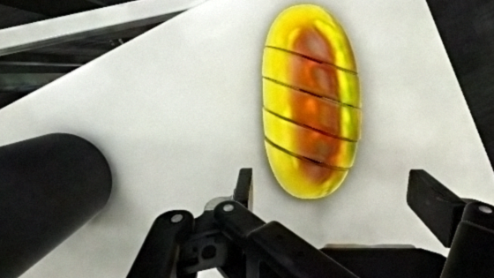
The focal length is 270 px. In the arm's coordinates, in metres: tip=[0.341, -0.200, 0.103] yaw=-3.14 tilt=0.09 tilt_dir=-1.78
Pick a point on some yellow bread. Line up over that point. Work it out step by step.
Yellow bread: pixel (313, 44)
Where the gripper would land: (315, 154)
Gap right in the picture ≈ -0.004 m
Gap up in the picture ≈ 0.079 m
Picture right, in the arm's axes = (cos(yaw), sin(yaw)) = (cos(-3.14), sin(-3.14)) = (-1.000, -0.002)
Picture up, in the arm's axes = (-sin(yaw), cos(yaw)) = (0.002, -1.000)
Move = gap right × picture right + gap up × picture up = -0.004 × (-1.000, -0.002) + 0.079 × (0.002, -1.000) = (0.004, -0.079) m
New position = tip + move = (0.341, -0.200) + (0.004, -0.079) = (0.345, -0.279) m
Length of the move = √(0.004² + (-0.079)²) = 0.079 m
Already lined up (within 0.02 m)? 0.079 ≥ 0.02, so no
